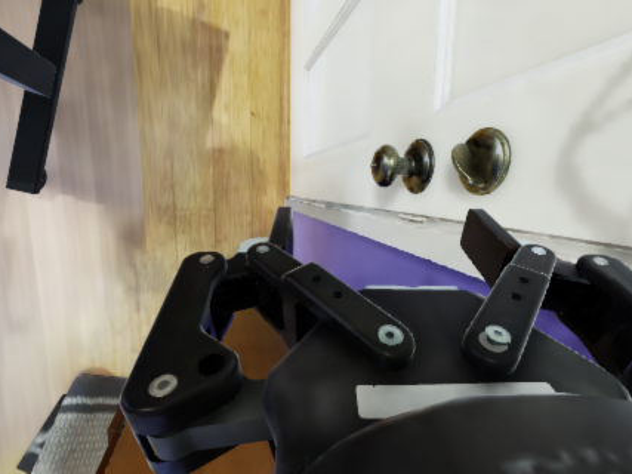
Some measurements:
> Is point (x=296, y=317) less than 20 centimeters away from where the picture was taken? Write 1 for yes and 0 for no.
1
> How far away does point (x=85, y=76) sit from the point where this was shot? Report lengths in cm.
104.9
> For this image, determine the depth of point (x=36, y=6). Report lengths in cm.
99.1
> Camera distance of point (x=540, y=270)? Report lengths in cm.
10.2
